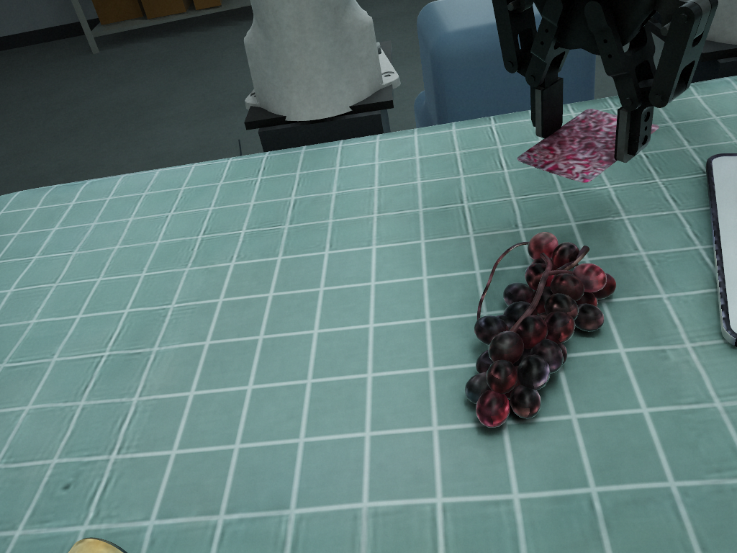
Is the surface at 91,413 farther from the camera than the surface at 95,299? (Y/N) N
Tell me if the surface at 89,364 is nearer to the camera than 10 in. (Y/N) N
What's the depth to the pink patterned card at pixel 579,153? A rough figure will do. about 18 in
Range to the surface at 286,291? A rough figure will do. about 20 in
